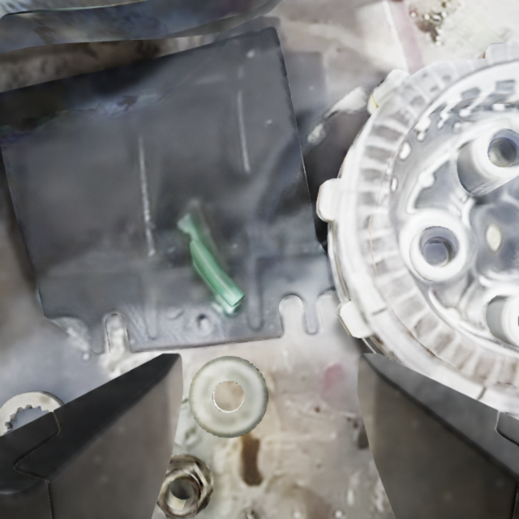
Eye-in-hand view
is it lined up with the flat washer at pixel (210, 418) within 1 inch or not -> no
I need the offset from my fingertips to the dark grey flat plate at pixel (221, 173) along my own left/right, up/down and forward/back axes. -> 1 inch left, 2 inches up, 3 inches forward
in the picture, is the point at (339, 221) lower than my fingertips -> no
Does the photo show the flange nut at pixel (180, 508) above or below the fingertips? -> below
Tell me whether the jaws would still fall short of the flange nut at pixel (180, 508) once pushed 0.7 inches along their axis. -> yes
